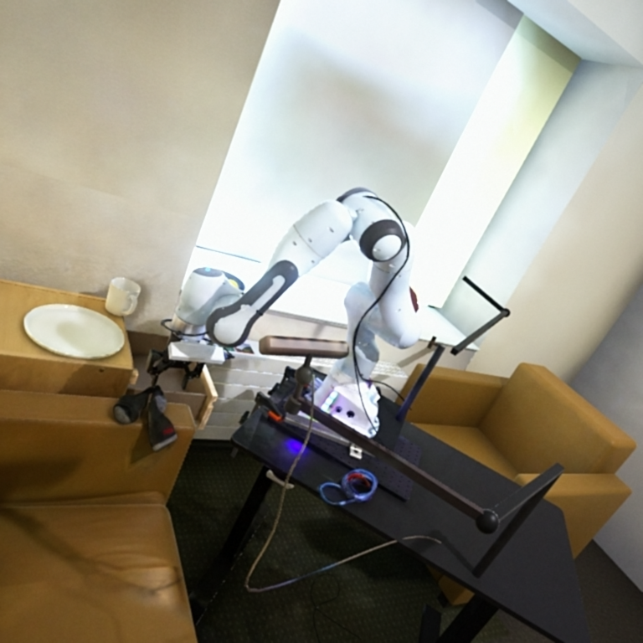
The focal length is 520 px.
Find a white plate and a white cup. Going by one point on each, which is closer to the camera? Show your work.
White plate: at (69, 328), depth ≈ 148.9 cm
White cup: at (125, 298), depth ≈ 164.0 cm
Depths: 148.9 < 164.0
Closer to the camera: white plate
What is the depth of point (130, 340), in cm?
180.5
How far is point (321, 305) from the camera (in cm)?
240.1
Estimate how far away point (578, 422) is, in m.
2.31
